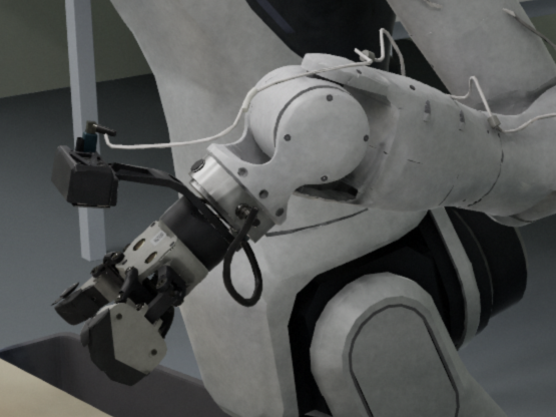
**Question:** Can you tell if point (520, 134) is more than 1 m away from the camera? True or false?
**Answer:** true

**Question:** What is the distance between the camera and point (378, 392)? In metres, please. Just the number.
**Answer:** 2.55

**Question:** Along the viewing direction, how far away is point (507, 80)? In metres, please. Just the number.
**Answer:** 2.32

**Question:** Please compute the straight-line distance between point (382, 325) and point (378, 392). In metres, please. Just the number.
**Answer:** 0.06

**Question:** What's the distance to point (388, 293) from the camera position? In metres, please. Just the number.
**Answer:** 2.54

